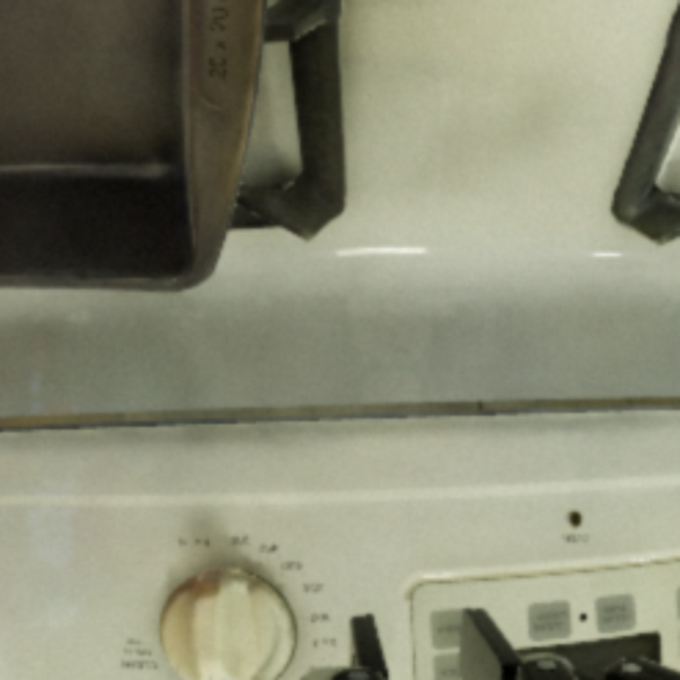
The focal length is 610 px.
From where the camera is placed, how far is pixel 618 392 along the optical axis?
296mm

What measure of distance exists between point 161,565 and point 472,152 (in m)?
0.223

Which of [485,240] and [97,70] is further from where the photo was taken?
[485,240]

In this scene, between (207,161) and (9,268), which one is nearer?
(207,161)

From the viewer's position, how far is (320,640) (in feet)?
0.682

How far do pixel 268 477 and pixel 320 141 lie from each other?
142 millimetres

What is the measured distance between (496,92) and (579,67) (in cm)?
3.7

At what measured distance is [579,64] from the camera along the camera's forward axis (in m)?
0.224

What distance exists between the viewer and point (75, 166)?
0.748 ft

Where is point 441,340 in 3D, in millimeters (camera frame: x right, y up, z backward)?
(52, 0, -307)

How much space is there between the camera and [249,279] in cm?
31.8

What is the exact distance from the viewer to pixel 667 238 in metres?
0.264

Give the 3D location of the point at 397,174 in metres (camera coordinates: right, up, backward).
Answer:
(0.027, 0.078, -0.278)

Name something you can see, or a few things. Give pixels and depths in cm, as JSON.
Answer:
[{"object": "oven temperature dial", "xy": [227, 648], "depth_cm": 19.4}, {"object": "burner grate", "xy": [645, 196], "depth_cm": 27.3}]

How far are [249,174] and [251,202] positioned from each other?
4.9 cm

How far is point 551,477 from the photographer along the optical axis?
0.748ft

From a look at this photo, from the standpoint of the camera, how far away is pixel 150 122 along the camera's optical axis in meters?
0.215

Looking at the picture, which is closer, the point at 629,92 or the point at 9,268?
the point at 9,268
